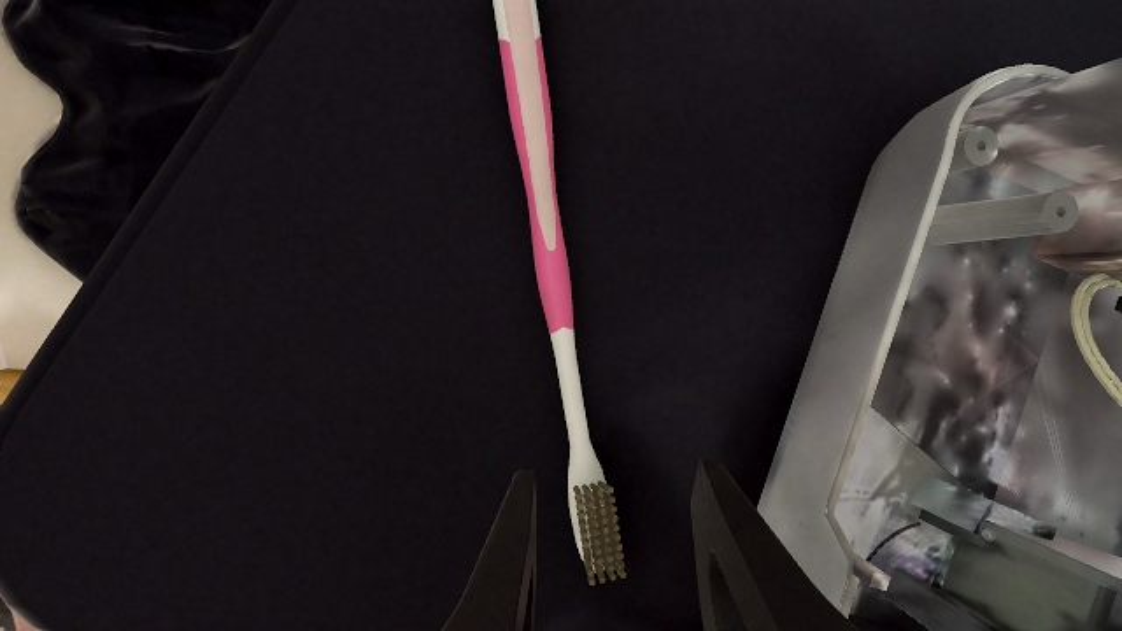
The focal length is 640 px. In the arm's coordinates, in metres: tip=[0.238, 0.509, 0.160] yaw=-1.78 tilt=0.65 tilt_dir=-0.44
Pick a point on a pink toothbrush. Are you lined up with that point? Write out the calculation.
Pink toothbrush: at (553, 290)
Spot straight below the gripper: (556, 413)
Offset right in the picture ≈ -0.002 m
Offset up in the picture ≈ 0.035 m
Picture right, in the arm's axes = (cos(yaw), sin(yaw)) = (cos(-1.78), sin(-1.78)) = (-0.208, -0.978)
Picture up, in the arm's axes = (-sin(yaw), cos(yaw)) = (0.978, -0.208)
Move = offset right × picture right + offset up × picture up = -0.002 × (-0.208, -0.978) + 0.035 × (0.978, -0.208) = (0.035, -0.005) m
Target = tip + move = (0.238, 0.509) + (0.035, -0.005) = (0.273, 0.504) m
Length of the move = √(0.035² + (-0.005)²) = 0.035 m
Lined up (within 0.02 m)? 0.035 ≥ 0.02, so no
